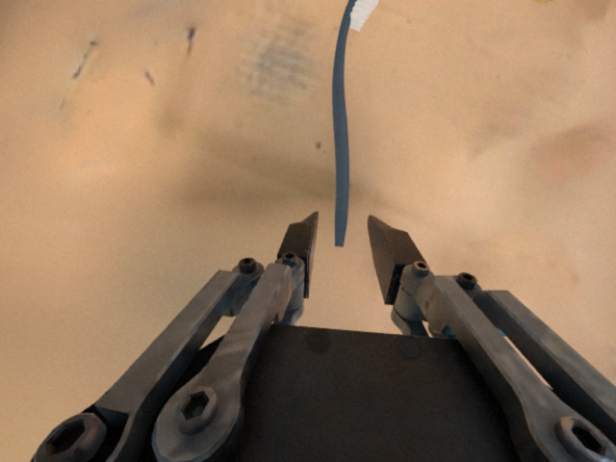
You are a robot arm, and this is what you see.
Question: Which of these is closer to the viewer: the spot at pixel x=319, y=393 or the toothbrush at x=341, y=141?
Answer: The closer one is the spot at pixel x=319, y=393.

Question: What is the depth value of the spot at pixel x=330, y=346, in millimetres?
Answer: I'd say 46 millimetres.

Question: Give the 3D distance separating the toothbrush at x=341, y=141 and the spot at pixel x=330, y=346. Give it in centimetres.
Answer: The distance is about 11.9 centimetres.

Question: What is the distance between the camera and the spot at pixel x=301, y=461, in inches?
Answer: About 1.2 inches.

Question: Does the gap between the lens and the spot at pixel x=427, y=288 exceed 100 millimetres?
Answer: No

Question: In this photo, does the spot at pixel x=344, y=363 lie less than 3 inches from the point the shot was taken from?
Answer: Yes

